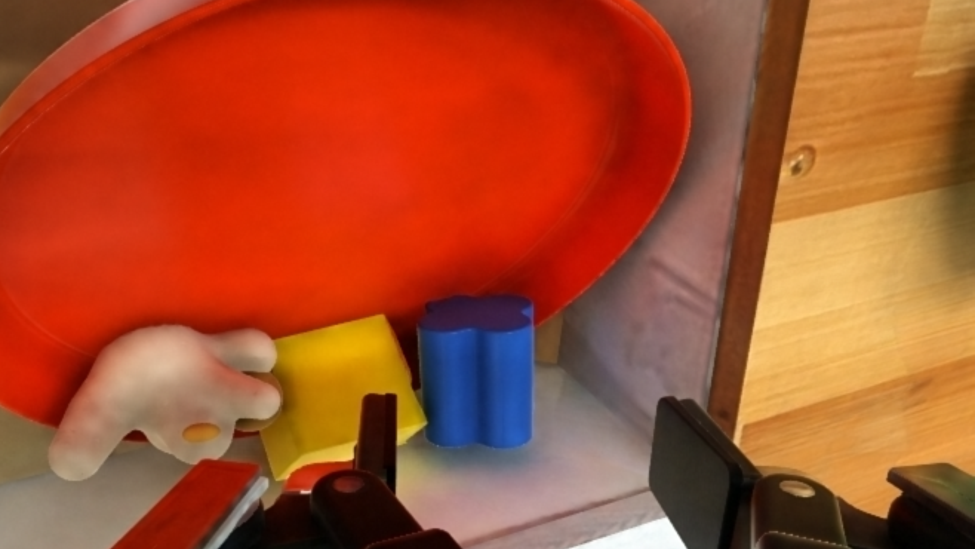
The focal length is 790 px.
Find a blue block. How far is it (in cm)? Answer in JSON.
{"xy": [463, 370], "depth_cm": 24.3}
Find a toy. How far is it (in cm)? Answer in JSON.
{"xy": [193, 419], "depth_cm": 21.3}
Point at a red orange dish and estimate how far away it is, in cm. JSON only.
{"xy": [227, 198], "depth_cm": 18.6}
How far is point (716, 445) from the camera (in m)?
0.140
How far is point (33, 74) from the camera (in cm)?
13.3
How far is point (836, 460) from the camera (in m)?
0.246
